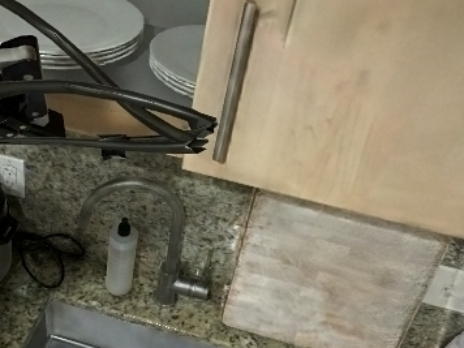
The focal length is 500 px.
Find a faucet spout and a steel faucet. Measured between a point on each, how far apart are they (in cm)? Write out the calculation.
Faucet spout: pixel (82, 219), depth ≈ 102.7 cm
Steel faucet: pixel (168, 287), depth ≈ 113.3 cm
Offset across the image ≈ 24.8 cm
Depth offset = 113.3 − 102.7 = 10.6 cm
Distance = √(offset across the image² + depth offset²) = √(24.8² + 10.6²) = 27.0 cm
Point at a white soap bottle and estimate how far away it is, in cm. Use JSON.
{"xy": [117, 286], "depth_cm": 115.6}
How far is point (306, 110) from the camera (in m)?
0.583
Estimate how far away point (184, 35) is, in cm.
78.6
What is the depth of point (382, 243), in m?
0.974
